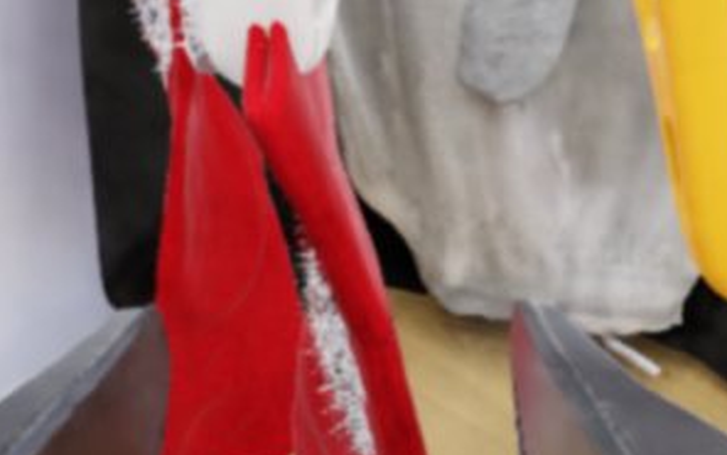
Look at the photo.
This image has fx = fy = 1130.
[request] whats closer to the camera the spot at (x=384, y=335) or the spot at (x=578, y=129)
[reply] The spot at (x=384, y=335)
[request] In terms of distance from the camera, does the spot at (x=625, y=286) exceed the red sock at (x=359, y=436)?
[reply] Yes
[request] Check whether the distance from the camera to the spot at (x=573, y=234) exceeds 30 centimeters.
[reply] Yes
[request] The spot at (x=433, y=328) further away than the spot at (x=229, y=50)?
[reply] Yes
